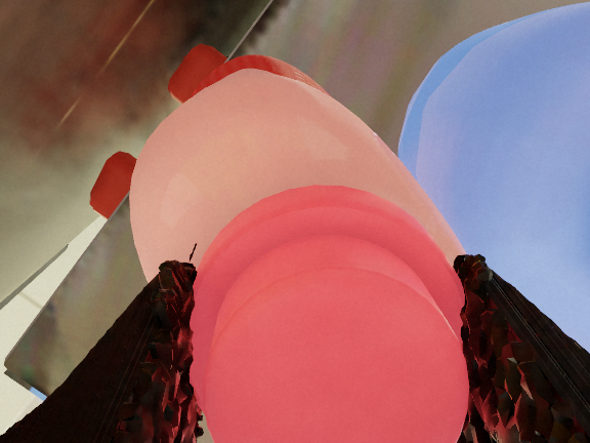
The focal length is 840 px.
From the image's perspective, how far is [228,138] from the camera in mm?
115

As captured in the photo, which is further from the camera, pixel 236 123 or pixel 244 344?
pixel 236 123

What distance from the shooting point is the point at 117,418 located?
7.0 centimetres

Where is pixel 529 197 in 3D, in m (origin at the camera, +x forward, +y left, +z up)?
(0.167, -0.046, 0.005)

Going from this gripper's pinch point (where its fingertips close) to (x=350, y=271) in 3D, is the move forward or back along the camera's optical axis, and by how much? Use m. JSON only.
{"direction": "back", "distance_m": 0.026}

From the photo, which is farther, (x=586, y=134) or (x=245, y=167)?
(x=586, y=134)

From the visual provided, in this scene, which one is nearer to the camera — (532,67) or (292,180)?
(292,180)

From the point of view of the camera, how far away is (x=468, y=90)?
192mm

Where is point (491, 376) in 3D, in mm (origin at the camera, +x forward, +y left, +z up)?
(90, -21, -17)

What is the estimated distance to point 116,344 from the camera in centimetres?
8.3

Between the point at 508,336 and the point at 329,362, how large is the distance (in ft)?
0.063

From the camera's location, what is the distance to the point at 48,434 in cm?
6.7

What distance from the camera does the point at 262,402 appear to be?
0.086 metres

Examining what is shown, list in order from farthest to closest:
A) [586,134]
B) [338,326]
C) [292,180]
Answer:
1. [586,134]
2. [292,180]
3. [338,326]

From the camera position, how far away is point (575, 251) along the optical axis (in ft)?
0.546

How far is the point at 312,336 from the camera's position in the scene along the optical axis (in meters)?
0.085

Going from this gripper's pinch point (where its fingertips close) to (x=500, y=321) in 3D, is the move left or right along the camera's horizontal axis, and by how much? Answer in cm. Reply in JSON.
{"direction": "right", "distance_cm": 1.8}

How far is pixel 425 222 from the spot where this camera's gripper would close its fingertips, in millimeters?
19

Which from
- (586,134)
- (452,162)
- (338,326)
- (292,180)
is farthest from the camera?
(452,162)

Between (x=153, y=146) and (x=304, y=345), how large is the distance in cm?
5.0

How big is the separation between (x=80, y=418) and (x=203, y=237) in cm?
4.6

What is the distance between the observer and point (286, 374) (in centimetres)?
8.5

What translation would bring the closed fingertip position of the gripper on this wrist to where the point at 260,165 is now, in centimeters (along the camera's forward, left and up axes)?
(0.2, 0.8, 1.8)

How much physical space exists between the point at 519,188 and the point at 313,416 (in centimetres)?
9.6

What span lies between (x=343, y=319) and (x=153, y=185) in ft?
0.147

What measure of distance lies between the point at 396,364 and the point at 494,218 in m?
0.094

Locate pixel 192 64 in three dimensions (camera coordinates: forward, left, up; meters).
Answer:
(0.360, 0.044, 0.068)
